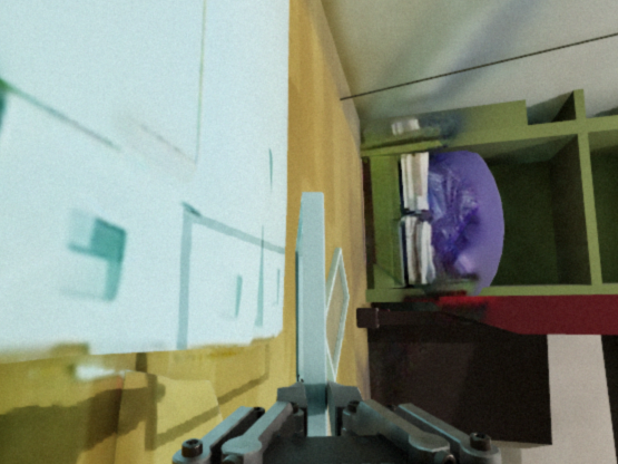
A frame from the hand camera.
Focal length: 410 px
What's the distance to the clear framed panel at (x=313, y=305) from the camera position?
A: 37.1 cm B: 21.3 cm C: 64.5 cm
=> B
Quick one: depth of pixel (x=65, y=1)?
A: 10.5 cm B: 17.1 cm
=> B
Give the 3D distance separating the clear framed panel at (x=313, y=305) and pixel (x=65, y=1).
A: 17.6 cm B: 2.5 cm C: 4.7 cm D: 9.1 cm
=> A
depth of pixel (x=238, y=296) relative to pixel (x=30, y=74), how much more
A: 35.1 cm B: 16.5 cm
=> B
How far does the camera sit from pixel (x=591, y=444)?
A: 237.1 cm B: 147.2 cm
=> B
Please give distance of pixel (x=30, y=74) from pixel (x=203, y=241).
A: 13.8 cm B: 4.2 cm C: 6.3 cm D: 9.3 cm
=> A
camera to pixel (x=203, y=241) distance pls
A: 16.1 cm B: 75.8 cm C: 26.9 cm D: 45.2 cm
=> C
